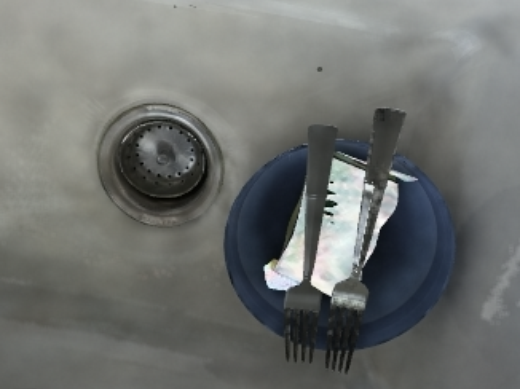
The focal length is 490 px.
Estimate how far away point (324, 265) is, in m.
0.402
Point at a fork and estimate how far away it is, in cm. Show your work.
Location: (351, 295)
Opposite edges: (332, 371), (393, 108)
Size in pixels = √((393 - 332)² + (371 - 108)²) = 270 px
True size ≈ 20.6 cm
Depth = focal length · true size / size in pixels = 490 · 20.6 / 270 = 37.4 cm
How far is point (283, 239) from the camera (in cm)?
43.3
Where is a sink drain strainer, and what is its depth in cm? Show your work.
Location: (144, 158)
Opposite edges: (132, 130), (191, 188)
Size in pixels = √((191 - 132)² + (188 - 130)²) = 83 px
True size ≈ 7.8 cm
Depth = focal length · true size / size in pixels = 490 · 7.8 / 83 = 46.0 cm
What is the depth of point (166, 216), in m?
0.453
